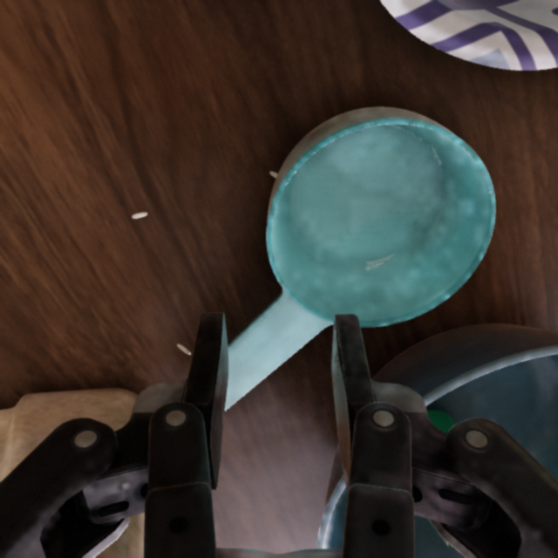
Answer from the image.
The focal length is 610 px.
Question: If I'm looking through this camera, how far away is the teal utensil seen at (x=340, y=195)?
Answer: About 24.1 centimetres

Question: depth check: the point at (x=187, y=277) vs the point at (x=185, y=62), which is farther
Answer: The point at (x=187, y=277)

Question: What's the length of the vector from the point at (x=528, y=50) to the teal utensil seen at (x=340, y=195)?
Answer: About 8.2 centimetres

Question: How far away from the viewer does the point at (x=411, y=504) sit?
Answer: About 10.8 centimetres

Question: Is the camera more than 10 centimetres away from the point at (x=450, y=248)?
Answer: Yes

